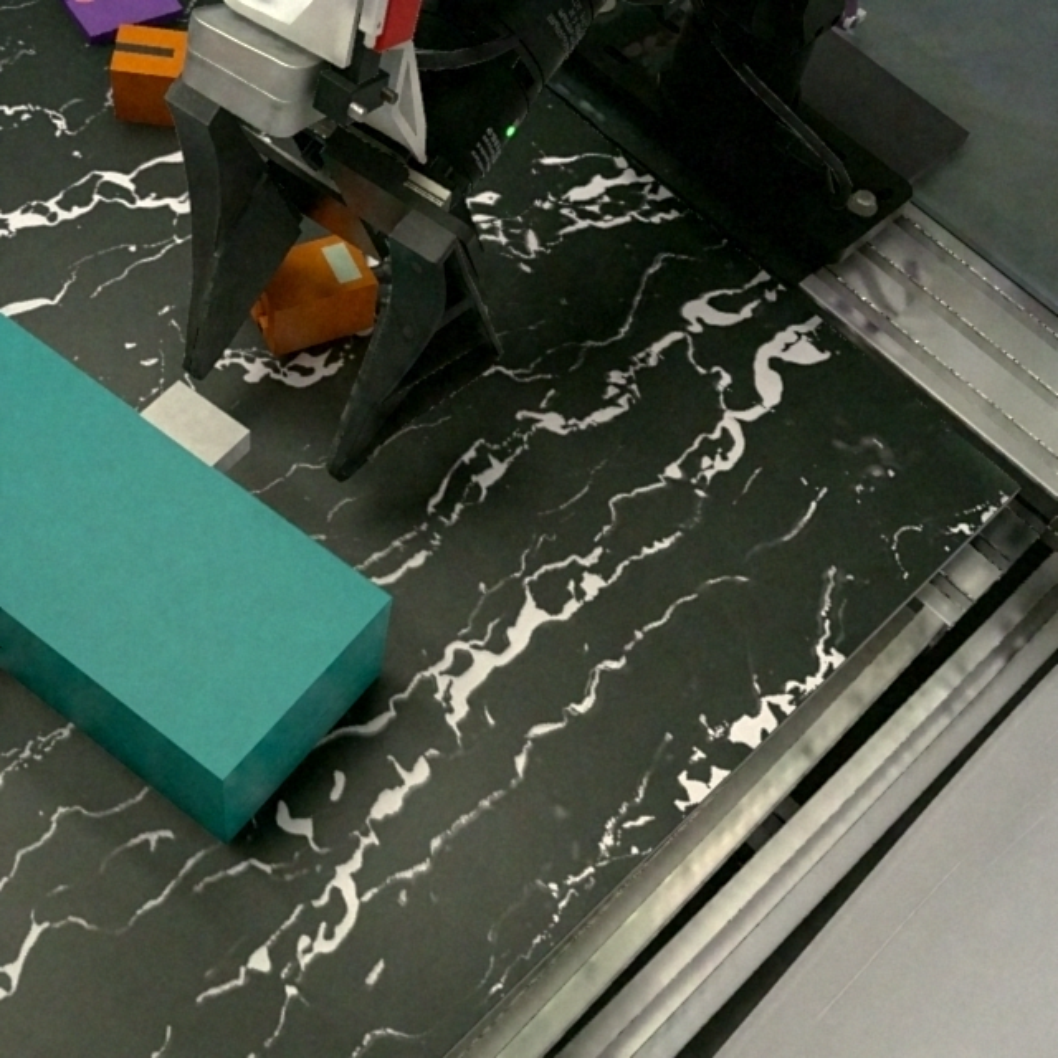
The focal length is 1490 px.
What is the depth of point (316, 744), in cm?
54.2
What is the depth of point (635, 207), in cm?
70.7
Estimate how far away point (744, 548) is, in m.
0.616
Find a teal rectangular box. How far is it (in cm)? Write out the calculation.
Pixel: (205, 577)
Endpoints: (32, 692), (242, 426)
Span in pixels = sqrt((242 - 32)^2 + (692 - 426)^2) = 339 px
Actual span: about 11.8 cm
Depth = focal length * actual span / span in pixels = 1490 * 11.8 / 339 = 51.9 cm
